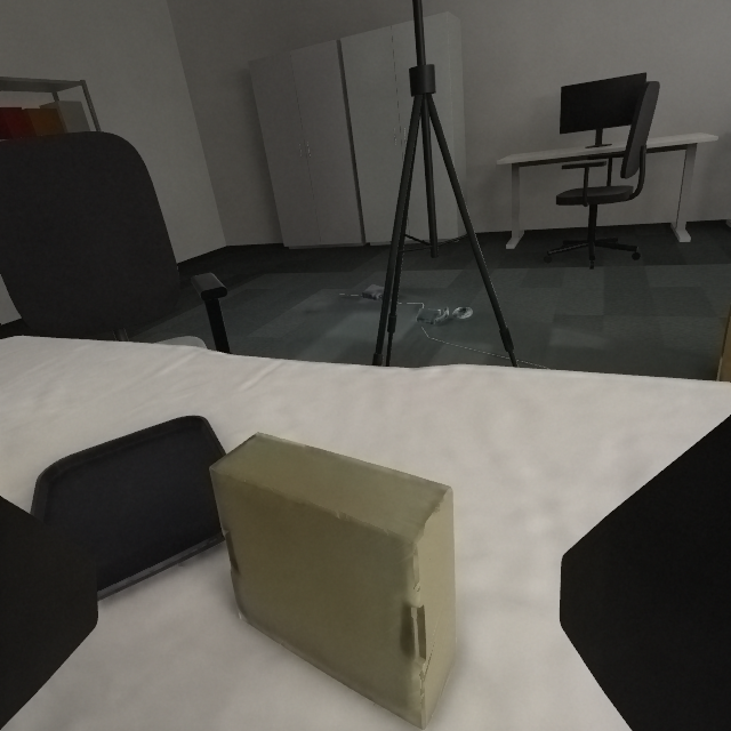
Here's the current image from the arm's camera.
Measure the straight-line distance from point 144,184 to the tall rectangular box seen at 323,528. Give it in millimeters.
Approx. 1517 mm

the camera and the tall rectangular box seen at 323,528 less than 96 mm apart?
No

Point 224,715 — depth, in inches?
Approx. 9.4 in

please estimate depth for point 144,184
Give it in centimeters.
Approx. 144.1 cm

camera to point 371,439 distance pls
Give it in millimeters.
Approx. 446 mm

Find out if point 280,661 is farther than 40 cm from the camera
No

